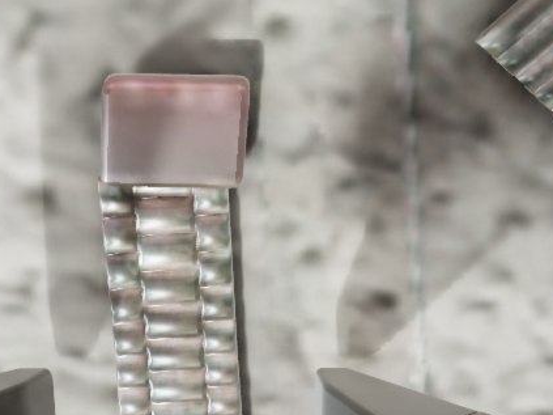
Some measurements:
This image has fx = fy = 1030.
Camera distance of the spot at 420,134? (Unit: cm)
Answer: 12.1 centimetres
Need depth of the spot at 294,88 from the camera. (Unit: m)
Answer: 0.119 metres
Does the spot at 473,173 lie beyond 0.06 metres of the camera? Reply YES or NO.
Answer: YES
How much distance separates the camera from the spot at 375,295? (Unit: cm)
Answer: 13.1 centimetres
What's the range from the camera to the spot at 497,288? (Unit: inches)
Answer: 5.1 inches
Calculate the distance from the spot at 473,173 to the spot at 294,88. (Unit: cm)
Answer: 2.4 centimetres
